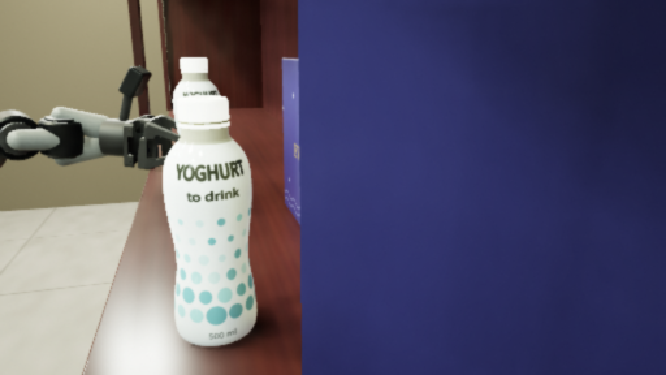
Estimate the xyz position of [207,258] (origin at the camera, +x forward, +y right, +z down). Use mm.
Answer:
(378, -100, 56)

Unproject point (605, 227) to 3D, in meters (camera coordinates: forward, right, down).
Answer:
(0.186, 0.106, 0.015)

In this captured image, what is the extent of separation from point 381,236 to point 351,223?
0.81 inches

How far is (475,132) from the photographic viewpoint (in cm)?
21.2

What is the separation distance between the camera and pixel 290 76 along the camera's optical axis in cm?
66.6

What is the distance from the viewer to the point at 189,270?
1.261 feet

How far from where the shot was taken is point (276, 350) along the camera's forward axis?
0.40 m

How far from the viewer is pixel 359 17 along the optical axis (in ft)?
0.78

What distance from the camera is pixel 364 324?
27.9 centimetres

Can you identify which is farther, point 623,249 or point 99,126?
point 99,126

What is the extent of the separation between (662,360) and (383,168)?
14.2cm

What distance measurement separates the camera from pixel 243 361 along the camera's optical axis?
383mm

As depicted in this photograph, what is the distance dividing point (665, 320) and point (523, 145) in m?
0.08

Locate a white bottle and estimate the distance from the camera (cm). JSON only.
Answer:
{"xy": [199, 173], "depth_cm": 35.6}

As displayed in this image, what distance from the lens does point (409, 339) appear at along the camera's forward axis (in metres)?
0.26

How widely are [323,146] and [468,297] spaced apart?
11.2 centimetres

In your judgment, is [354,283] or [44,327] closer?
[354,283]

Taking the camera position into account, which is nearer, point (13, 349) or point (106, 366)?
point (106, 366)
